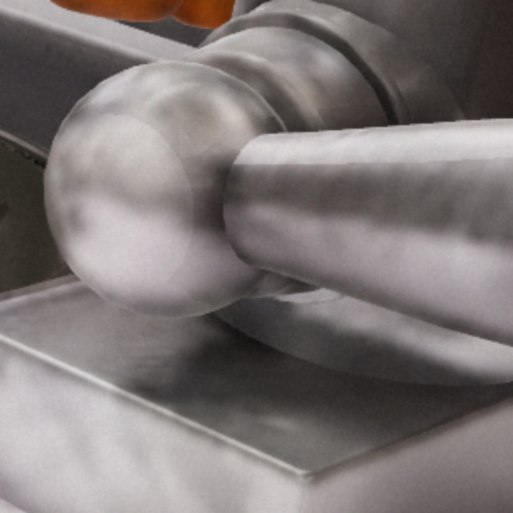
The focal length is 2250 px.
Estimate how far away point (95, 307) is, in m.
0.254
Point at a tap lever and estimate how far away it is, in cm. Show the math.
Location: (165, 171)
Opposite edges: (275, 296), (297, 30)
Size in the image = sqrt((297 - 275)**2 + (296 - 30)**2) = 267 px
Actual size ~ 2.7 cm
Distance = focal length * actual size / size in the image = 2250 * 2.7 / 267 = 22.8 cm
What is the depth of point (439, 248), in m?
0.192
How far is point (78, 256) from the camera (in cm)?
21.7
